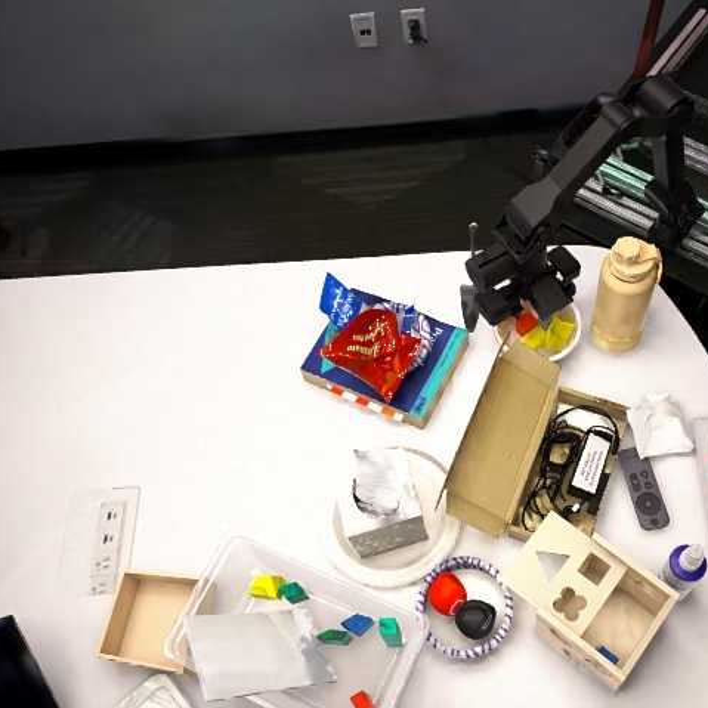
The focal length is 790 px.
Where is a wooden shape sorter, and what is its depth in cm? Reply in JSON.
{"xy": [606, 612], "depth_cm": 119.8}
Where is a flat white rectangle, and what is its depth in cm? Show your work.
Position in the image: (246, 643)
Edge pixels: (254, 612), (266, 692)
Apparent span = √((266 − 254)² + (692 − 612)²) = 81 px
Actual span ≈ 11.6 cm
Distance from the camera = focal length × actual span ÷ apparent span = 790 × 11.6 ÷ 81 = 113.1 cm
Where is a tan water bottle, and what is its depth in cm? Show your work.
Position in the image: (624, 325)
Edge pixels: (595, 299), (647, 312)
Apparent span = √((647 − 595)² + (312 − 299)²) = 54 px
Actual span ≈ 9.0 cm
Distance from the camera = focal length × actual span ÷ apparent span = 790 × 9.0 ÷ 54 = 131.7 cm
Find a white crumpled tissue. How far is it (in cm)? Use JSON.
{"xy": [667, 427], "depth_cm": 133.1}
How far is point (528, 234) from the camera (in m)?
1.15
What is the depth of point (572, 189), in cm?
114.9
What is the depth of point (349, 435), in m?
1.37
